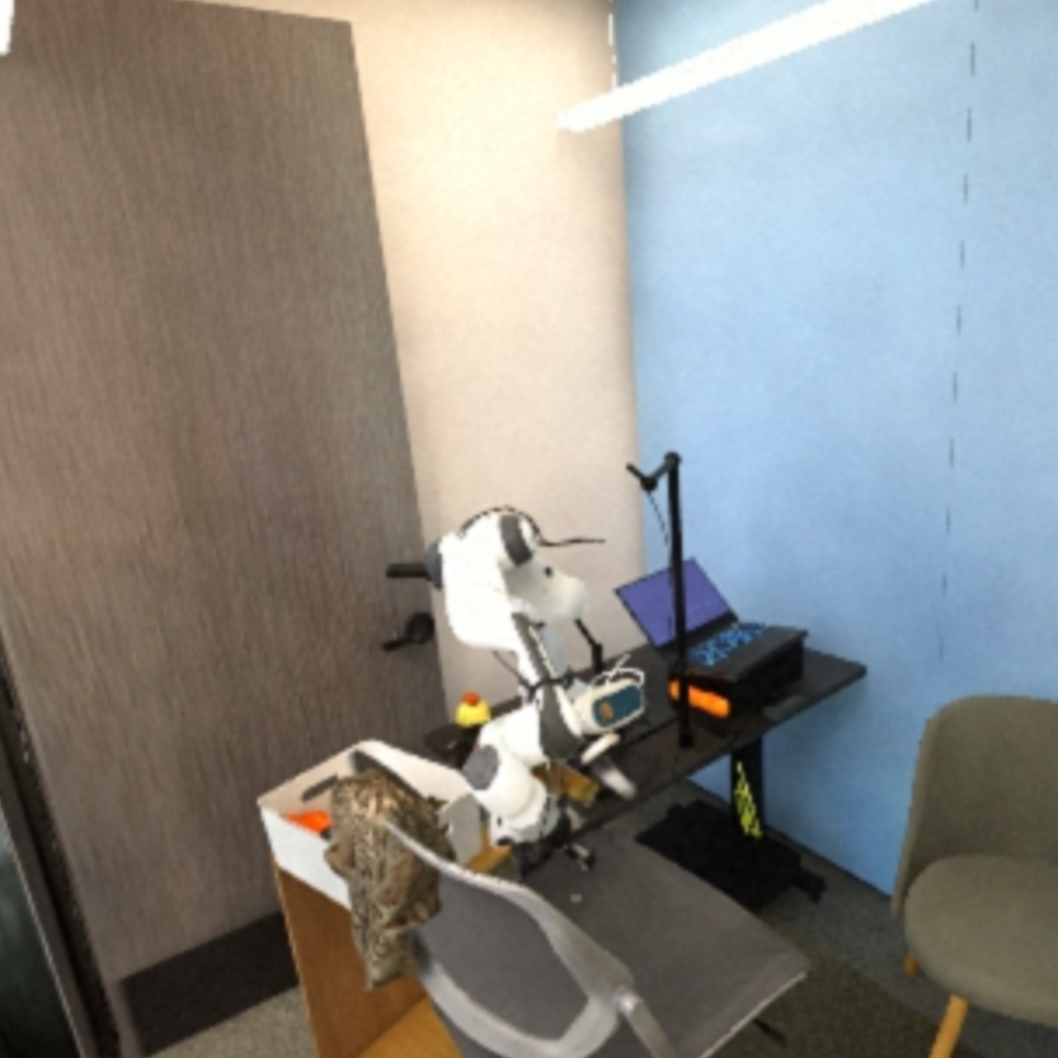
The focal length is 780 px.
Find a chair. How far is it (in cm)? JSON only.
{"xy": [1021, 795], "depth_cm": 186.7}
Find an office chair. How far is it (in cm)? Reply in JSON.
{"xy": [495, 972], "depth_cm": 100.1}
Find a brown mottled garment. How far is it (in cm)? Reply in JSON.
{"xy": [360, 861], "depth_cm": 100.0}
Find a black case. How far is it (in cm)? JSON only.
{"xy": [760, 680], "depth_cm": 201.2}
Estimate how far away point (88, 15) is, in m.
1.536
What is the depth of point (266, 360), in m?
1.833
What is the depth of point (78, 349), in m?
1.632
